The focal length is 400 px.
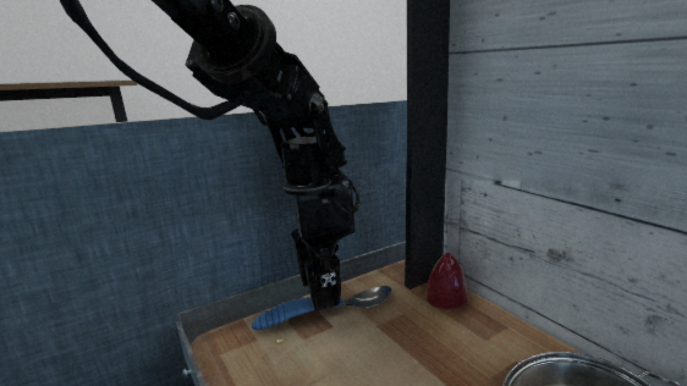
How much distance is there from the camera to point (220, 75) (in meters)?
0.243

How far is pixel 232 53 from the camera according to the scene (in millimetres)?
238

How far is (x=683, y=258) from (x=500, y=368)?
144mm

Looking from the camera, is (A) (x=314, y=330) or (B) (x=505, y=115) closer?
(B) (x=505, y=115)

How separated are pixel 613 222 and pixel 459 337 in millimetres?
151

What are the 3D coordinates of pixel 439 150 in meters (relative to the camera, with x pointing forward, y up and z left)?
(0.373, 0.039, -0.097)

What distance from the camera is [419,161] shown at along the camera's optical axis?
36.1 centimetres

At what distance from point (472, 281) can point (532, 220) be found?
10.4 centimetres

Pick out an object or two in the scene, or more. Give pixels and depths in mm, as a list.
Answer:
- spoon (296, 308): 356 mm

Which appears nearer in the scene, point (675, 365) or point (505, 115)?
point (675, 365)

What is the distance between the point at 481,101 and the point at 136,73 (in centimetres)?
24.9

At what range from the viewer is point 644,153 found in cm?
22.1

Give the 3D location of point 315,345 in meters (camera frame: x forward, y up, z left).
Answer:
(0.329, -0.128, 0.018)

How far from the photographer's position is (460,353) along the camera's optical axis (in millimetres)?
299

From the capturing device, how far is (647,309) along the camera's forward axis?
0.769 feet

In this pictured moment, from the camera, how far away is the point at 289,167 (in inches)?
12.80

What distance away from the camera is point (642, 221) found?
22.9 cm
